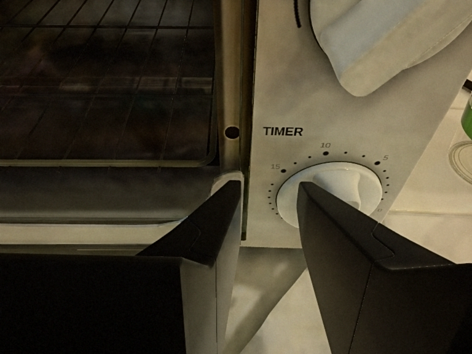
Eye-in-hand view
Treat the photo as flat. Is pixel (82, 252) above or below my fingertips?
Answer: In the photo, pixel (82, 252) is below the fingertips.
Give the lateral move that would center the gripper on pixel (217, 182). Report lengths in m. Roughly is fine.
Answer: For the fingers to line up with pixel (217, 182), the hand should shift 0.02 meters to the left.
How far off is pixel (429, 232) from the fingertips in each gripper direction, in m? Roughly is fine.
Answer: In the tool frame, pixel (429, 232) is offset from the fingertips by 0.10 meters to the right, 0.06 meters down and 0.06 meters forward.
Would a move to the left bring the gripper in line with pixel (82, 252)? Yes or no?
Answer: yes
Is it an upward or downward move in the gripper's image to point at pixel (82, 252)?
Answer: To point right at pixel (82, 252), the image-frame shift for the gripper is down.
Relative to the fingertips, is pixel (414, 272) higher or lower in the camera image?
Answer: Pixel (414, 272) is lower in the camera image.
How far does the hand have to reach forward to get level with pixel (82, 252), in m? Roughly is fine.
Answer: Measured along the approach axis, the fingertips are short of pixel (82, 252) by 0.05 meters.
